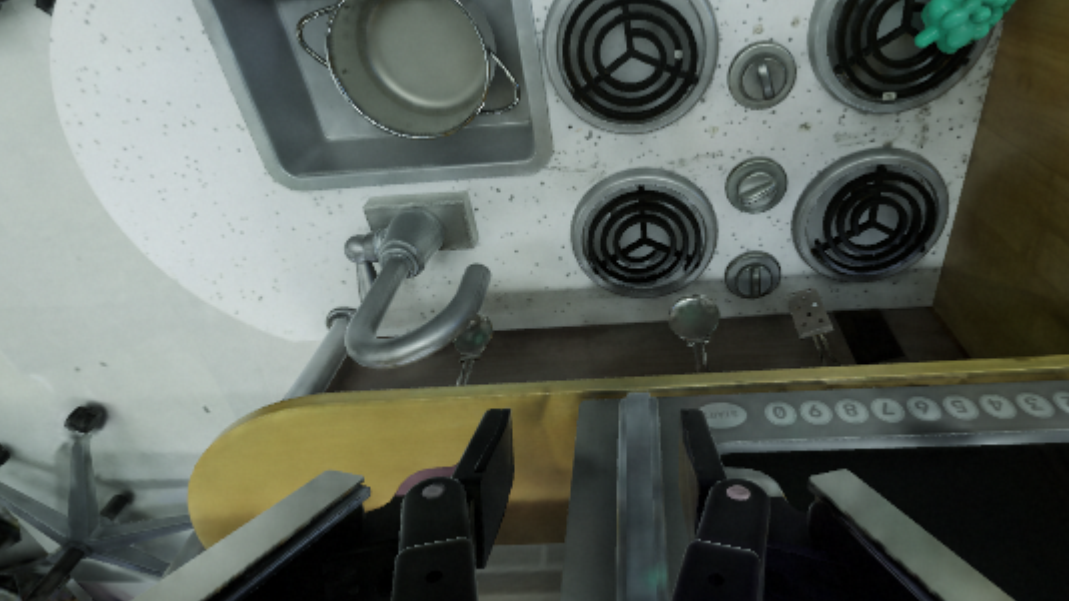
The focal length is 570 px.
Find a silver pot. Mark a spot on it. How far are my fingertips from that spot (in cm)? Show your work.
Where the fingertips would meet: pixel (596, 435), depth ~ 16.2 cm
Silver pot: pixel (413, 87), depth ~ 52.5 cm
Ahead = object depth - fingertip depth = 52.5 - 16.2 = 36.3 cm
Right of the fingertips ~ -18.2 cm
Down from the fingertips ~ -19.4 cm
Distance = sqrt(ahead**2 + right**2 + down**2) = sqrt(36.3**2 + (-18.2)**2 + (-19.4)**2) = 45.0 cm
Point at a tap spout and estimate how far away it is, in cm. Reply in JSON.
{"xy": [379, 353], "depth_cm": 35.2}
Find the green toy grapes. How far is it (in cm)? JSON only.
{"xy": [979, 1], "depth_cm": 37.0}
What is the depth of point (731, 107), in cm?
46.4
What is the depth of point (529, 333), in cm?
58.1
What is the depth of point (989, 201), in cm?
45.9
